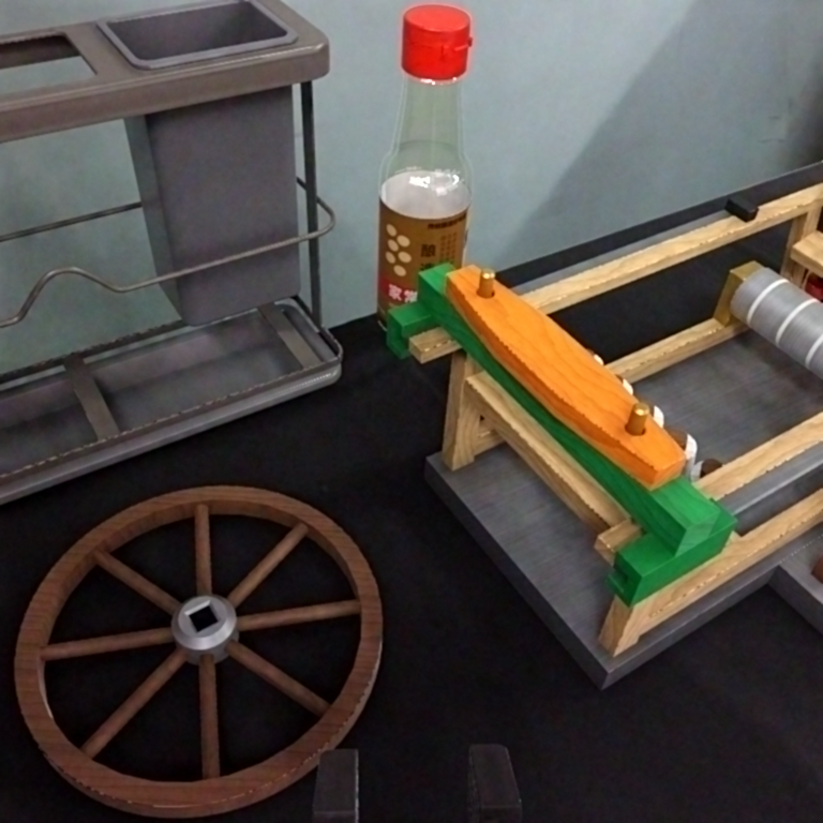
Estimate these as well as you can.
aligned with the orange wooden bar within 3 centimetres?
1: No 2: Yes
1
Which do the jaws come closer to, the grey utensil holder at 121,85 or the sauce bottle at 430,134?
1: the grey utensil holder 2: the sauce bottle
1
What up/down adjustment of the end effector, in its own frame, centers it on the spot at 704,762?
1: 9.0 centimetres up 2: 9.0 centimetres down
2
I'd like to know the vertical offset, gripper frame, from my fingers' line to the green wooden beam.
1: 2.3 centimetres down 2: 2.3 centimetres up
2
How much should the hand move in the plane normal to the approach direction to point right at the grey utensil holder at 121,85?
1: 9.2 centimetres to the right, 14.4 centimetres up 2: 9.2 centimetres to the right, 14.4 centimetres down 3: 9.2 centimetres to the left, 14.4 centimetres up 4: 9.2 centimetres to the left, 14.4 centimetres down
3
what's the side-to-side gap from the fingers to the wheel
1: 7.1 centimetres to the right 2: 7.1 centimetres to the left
2
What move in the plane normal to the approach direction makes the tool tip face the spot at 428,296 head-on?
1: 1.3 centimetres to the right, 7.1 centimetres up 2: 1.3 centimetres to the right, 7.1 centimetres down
1
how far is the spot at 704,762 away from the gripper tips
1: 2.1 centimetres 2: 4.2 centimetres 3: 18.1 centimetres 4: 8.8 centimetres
3
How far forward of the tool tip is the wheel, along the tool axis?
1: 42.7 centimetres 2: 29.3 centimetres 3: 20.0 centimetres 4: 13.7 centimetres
4
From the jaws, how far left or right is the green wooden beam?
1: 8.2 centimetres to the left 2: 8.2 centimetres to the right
2
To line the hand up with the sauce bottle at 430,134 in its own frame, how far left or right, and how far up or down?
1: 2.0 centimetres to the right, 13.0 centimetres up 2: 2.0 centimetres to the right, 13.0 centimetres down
1
